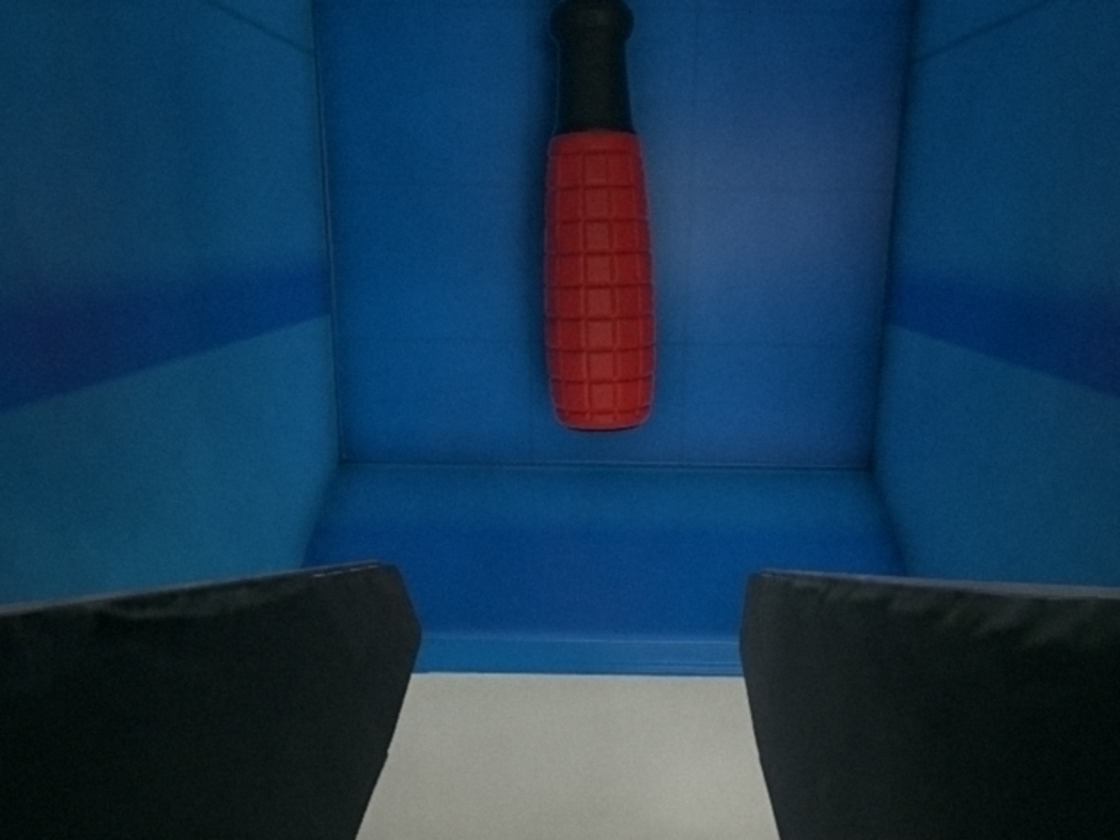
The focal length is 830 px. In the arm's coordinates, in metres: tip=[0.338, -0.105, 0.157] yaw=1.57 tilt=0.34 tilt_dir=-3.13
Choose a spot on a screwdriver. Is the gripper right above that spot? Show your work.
Screwdriver: at (611, 269)
Going straight down, the gripper lands at: (590, 402)
Gap right in the picture ≈ 0.004 m
Gap up in the picture ≈ 0.026 m
Picture right, in the arm's axes = (cos(yaw), sin(yaw)) = (cos(1.57), sin(1.57)) = (0.001, 1.000)
Picture up, in the arm's axes = (-sin(yaw), cos(yaw)) = (-1.000, 0.001)
Move = gap right · picture right + gap up · picture up = 0.004 · (0.001, 1.000) + 0.026 · (-1.000, 0.001) = (-0.026, 0.004) m
New position = tip + move = (0.338, -0.105) + (-0.026, 0.004) = (0.312, -0.101) m
Distance to move = √((-0.026)² + 0.004²) = 0.026 m
Lined up (within 0.02 m)? 0.026 ≥ 0.02, so no
